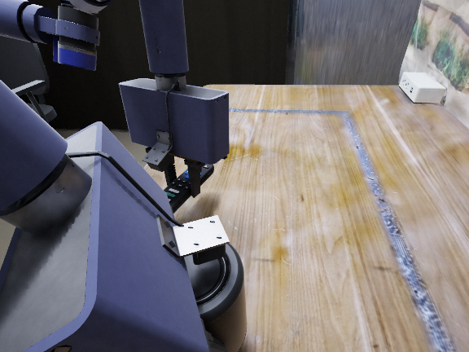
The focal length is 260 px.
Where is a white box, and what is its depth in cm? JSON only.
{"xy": [409, 83], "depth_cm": 78.4}
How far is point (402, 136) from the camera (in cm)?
62.0
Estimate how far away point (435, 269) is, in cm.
35.1
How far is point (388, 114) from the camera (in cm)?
71.2
